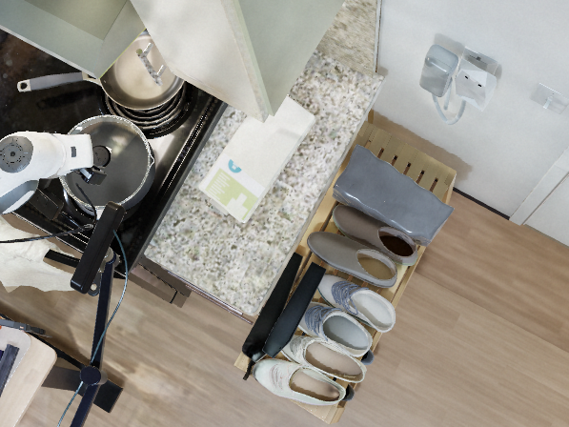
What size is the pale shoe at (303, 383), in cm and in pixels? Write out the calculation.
Real span ≈ 23.3 cm
Endpoints: (252, 369), (344, 395)
Apparent span = √((344 − 252)² + (395 − 369)²) = 96 px
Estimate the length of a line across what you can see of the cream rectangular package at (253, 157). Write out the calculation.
Real span ≈ 29.7 cm
Endpoints: (218, 209), (294, 100)
Apparent span = √((294 − 218)² + (209 − 100)²) = 133 px
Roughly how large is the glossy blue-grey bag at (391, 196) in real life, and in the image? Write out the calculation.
Real span ≈ 27.2 cm
Endpoints: (344, 170), (443, 225)
Apparent span = √((443 − 344)² + (225 − 170)²) = 113 px
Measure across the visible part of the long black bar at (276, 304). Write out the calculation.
Real span ≈ 28.2 cm
Endpoints: (250, 358), (301, 255)
Apparent span = √((301 − 250)² + (358 − 255)²) = 115 px
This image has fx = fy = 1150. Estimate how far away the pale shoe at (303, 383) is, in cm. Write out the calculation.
Depth = focal length × real span / apparent span = 1150 × 23.3 / 96 = 279.1 cm
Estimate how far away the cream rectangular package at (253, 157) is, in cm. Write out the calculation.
Depth = focal length × real span / apparent span = 1150 × 29.7 / 133 = 256.8 cm
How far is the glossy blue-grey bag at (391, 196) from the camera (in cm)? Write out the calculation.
Depth = focal length × real span / apparent span = 1150 × 27.2 / 113 = 276.8 cm
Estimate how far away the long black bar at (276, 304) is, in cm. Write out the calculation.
Depth = focal length × real span / apparent span = 1150 × 28.2 / 115 = 282.0 cm
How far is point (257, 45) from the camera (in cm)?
166.4
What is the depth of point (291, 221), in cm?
256.3
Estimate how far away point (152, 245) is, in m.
2.582
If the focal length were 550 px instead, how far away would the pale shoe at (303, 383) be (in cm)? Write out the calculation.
Depth = focal length × real span / apparent span = 550 × 23.3 / 96 = 133.5 cm
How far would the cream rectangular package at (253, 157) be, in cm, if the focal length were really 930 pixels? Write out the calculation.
Depth = focal length × real span / apparent span = 930 × 29.7 / 133 = 207.7 cm
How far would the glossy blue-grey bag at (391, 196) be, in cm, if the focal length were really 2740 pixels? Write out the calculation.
Depth = focal length × real span / apparent span = 2740 × 27.2 / 113 = 659.5 cm
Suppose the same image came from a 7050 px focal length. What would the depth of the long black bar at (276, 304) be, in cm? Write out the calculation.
Depth = focal length × real span / apparent span = 7050 × 28.2 / 115 = 1728.8 cm
